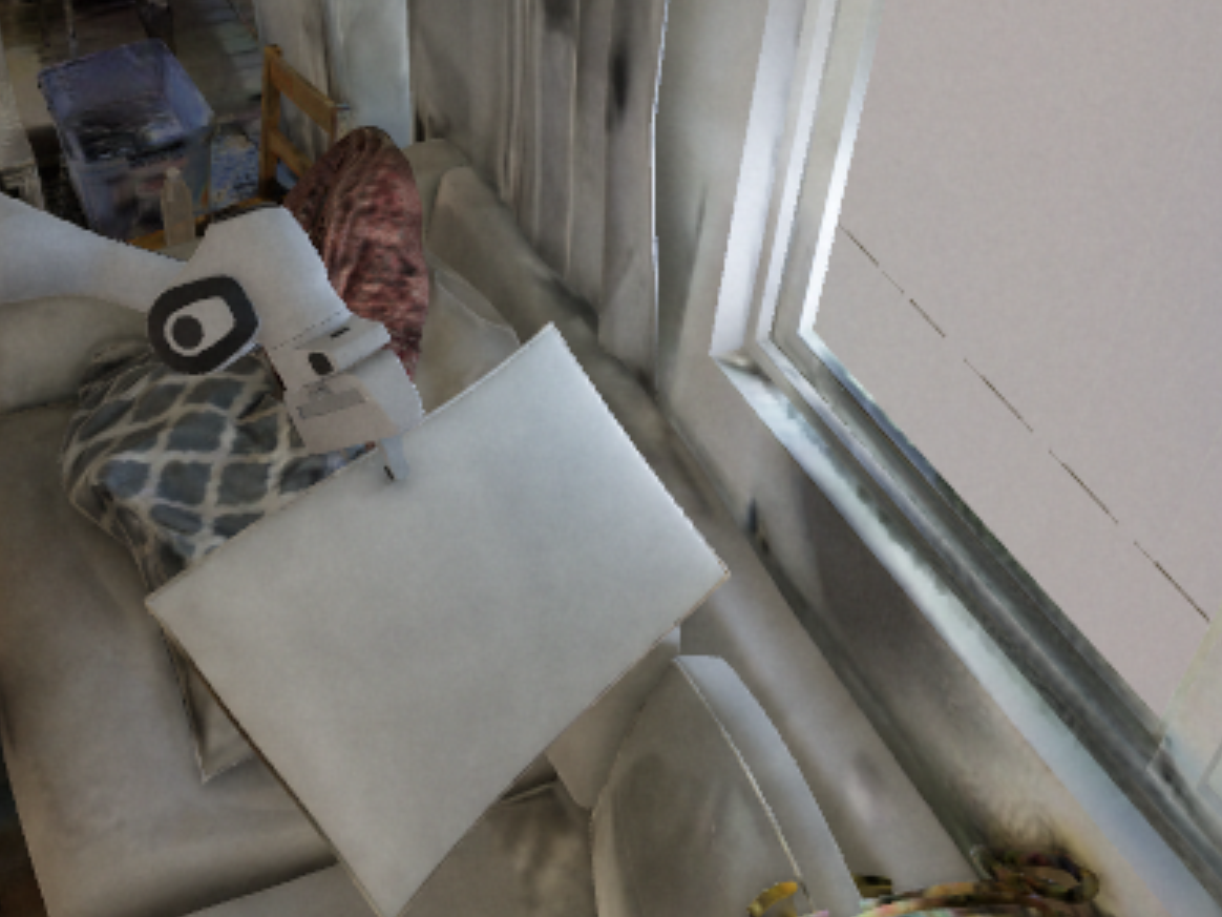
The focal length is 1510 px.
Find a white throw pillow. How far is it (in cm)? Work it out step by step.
Position in the image: (332, 660)
Edges: (347, 463), (552, 743)
Apparent size = √((552 - 347)² + (743 - 463)²) = 347 px
Physical size ≈ 32.6 cm
Distance = focal length · physical size / apparent size = 1510 · 32.6 / 347 = 141.9 cm
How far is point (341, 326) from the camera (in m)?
1.415
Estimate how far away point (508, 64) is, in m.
2.422
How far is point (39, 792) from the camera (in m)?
2.020
